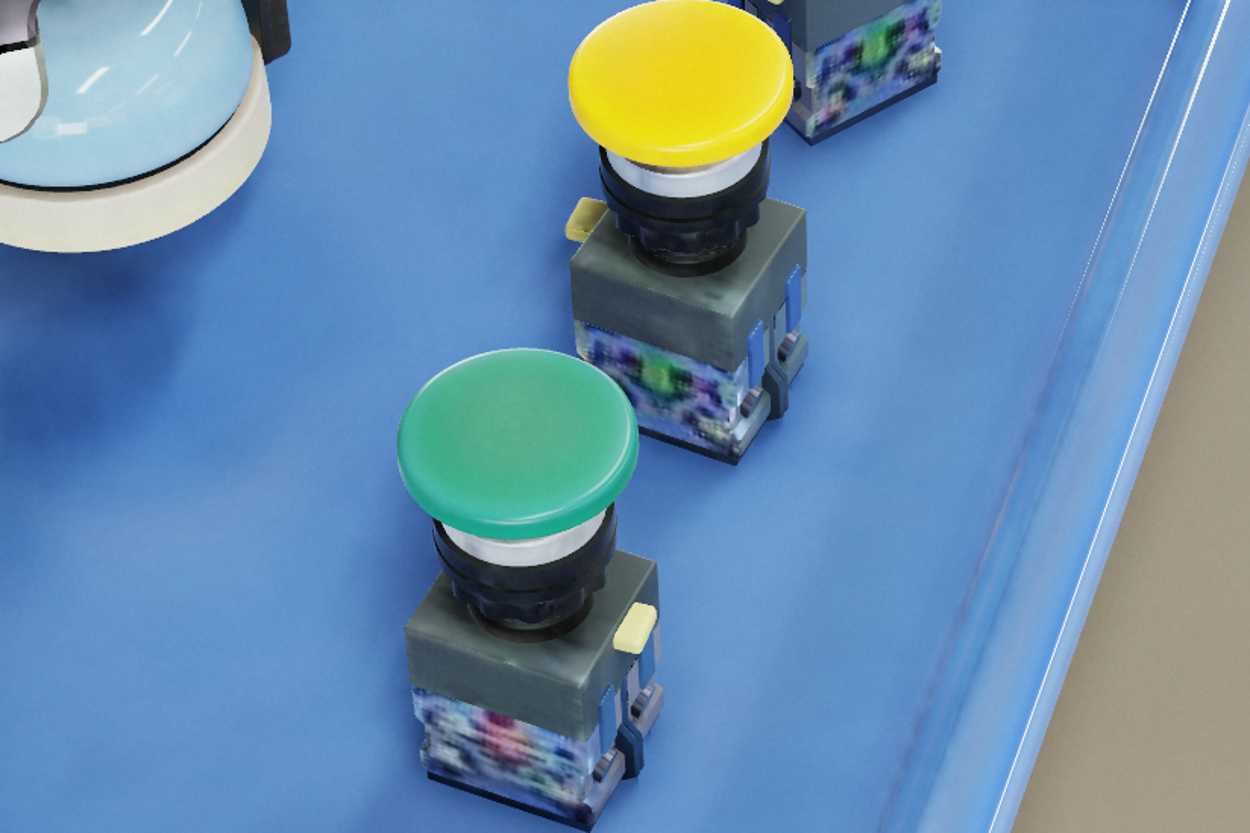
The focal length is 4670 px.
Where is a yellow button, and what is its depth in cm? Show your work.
Pixel: (721, 323)
Edges: (566, 234), (807, 231)
Apparent size = sqrt((807 - 566)^2 + (234 - 231)^2) = 241 px
True size: about 4.2 cm
Distance = focal length * true size / apparent size = 4670 * 4.2 / 241 = 81.4 cm
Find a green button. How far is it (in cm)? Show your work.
Pixel: (527, 594)
Edges: (424, 596), (658, 585)
Apparent size = sqrt((658 - 424)^2 + (596 - 585)^2) = 234 px
True size: about 3.8 cm
Distance = focal length * true size / apparent size = 4670 * 3.8 / 234 = 75.8 cm
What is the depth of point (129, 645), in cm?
80.0
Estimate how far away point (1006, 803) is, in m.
0.739
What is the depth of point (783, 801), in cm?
77.5
